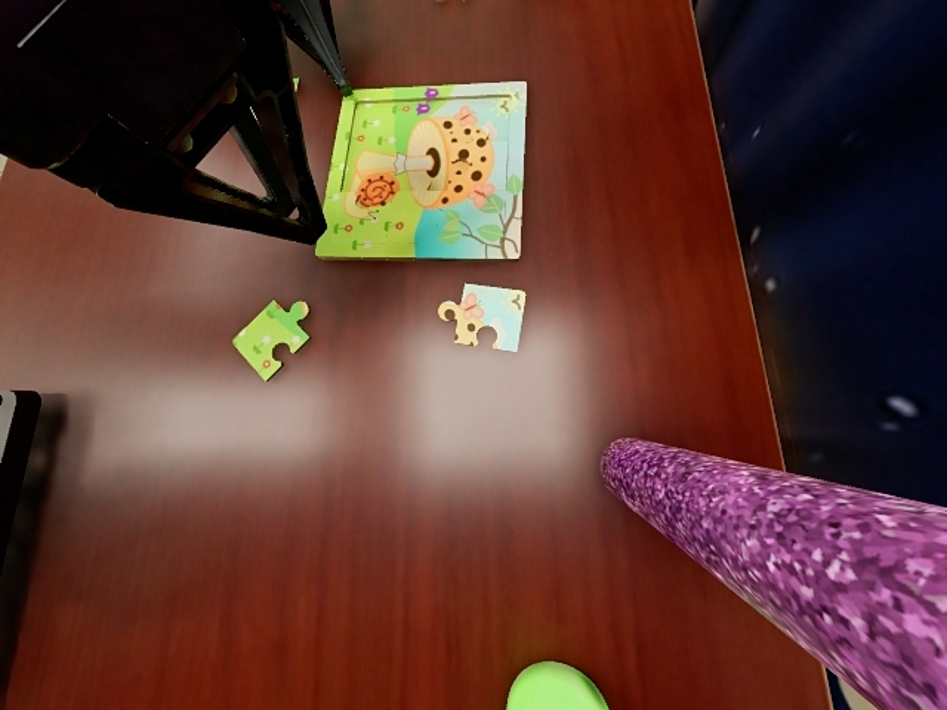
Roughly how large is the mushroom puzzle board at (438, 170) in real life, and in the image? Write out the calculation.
Real span ≈ 14.4 cm
Edges: (330, 169), (523, 172)
Span in pixels = √((523 - 330)² + (172 - 169)²) = 193 px
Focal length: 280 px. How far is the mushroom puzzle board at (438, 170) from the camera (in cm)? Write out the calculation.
Distance from the camera = focal length · real span / span in pixels = 280 · 14.4 / 193 = 20.9 cm
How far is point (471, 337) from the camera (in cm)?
17.8
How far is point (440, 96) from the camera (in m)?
0.21
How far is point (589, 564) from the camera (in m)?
0.15
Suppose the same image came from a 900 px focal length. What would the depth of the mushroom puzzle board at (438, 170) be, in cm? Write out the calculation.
Distance from the camera = focal length · real span / span in pixels = 900 · 14.4 / 193 = 67.2 cm
